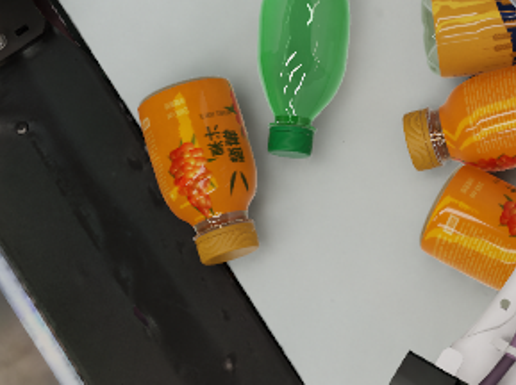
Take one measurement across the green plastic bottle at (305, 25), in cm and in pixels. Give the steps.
Actual size ≈ 6.1 cm
Edge pixels: (259, 21), (349, 30)
Size in the image = sqrt((349 - 259)^2 + (30 - 21)^2) = 90 px
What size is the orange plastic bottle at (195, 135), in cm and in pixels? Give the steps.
Actual size ≈ 10.3 cm
Edge pixels: (179, 82), (225, 231)
Size in the image = sqrt((225 - 179)^2 + (231 - 82)^2) = 156 px
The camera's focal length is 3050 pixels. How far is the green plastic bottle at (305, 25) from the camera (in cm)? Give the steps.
Depth = focal length * actual size / size in the image = 3050 * 6.1 / 90 = 206.7 cm
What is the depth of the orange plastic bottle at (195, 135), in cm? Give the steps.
Depth = focal length * actual size / size in the image = 3050 * 10.3 / 156 = 201.4 cm
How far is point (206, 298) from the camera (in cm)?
203.4
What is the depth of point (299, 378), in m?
2.02
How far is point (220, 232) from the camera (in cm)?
199.5
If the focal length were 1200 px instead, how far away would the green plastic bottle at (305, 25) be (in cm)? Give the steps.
Depth = focal length * actual size / size in the image = 1200 * 6.1 / 90 = 81.3 cm
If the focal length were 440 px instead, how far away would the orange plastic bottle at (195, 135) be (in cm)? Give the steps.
Depth = focal length * actual size / size in the image = 440 * 10.3 / 156 = 29.1 cm
